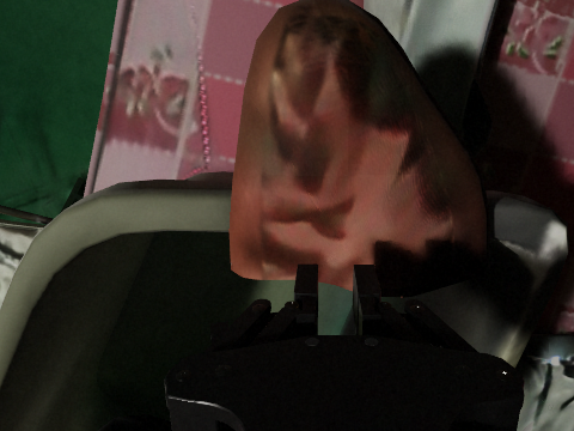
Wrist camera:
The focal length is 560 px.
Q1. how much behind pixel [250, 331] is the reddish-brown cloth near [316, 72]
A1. Approximately 7.4 cm.

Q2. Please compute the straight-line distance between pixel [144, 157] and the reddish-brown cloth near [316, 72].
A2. Approximately 34.1 cm.

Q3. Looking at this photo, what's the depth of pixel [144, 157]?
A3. Approximately 54.9 cm.

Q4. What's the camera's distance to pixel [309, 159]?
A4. Approximately 24.9 cm.

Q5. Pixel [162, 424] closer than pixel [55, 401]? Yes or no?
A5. Yes.

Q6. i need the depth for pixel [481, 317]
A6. Approximately 34.9 cm.

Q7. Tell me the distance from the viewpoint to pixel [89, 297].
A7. Approximately 39.6 cm.

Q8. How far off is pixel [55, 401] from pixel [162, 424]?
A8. Approximately 11.2 cm.

